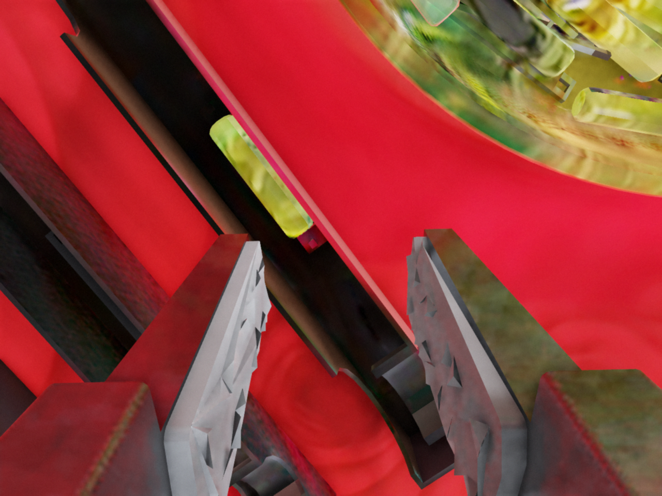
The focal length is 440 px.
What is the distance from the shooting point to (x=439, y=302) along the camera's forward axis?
52mm

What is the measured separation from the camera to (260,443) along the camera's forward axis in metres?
0.134

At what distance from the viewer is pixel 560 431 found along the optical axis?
0.028 m

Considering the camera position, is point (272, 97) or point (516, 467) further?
point (272, 97)

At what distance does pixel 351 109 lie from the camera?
0.134 m

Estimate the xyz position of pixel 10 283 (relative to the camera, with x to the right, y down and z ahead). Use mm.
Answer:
(-88, 10, 121)

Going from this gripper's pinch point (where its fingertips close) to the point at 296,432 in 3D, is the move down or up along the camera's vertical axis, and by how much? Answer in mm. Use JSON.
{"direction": "down", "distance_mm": 59}

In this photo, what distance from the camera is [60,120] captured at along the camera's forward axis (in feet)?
0.442

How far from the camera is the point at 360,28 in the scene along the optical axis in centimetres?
10.6

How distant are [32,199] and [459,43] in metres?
0.124

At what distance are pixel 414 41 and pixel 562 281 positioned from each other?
0.090 metres

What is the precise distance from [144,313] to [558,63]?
0.135 meters

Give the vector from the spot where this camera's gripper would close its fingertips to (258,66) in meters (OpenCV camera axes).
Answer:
(-0.023, -0.060, 0.060)

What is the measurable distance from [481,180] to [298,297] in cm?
6.9

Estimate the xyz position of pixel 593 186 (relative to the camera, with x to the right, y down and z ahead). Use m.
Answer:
(0.082, -0.019, 0.137)

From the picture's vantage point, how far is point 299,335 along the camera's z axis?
120 mm

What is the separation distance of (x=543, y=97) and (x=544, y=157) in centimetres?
3.0

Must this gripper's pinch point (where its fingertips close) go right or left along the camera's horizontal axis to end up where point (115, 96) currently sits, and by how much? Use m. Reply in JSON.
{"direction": "left", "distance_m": 0.055}

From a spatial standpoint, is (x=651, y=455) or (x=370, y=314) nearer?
(x=651, y=455)

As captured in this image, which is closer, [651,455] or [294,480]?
[651,455]

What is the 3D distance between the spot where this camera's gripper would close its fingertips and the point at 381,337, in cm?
7.7

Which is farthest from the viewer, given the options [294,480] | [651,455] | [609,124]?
[294,480]

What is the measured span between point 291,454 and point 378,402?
0.034 meters

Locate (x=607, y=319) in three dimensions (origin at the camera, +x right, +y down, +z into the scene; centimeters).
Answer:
(9.1, 2.4, 14.4)

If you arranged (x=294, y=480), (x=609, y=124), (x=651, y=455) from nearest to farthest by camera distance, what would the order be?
1. (x=651, y=455)
2. (x=609, y=124)
3. (x=294, y=480)

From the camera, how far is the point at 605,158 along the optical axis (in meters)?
0.108

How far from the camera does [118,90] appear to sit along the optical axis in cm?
11.5
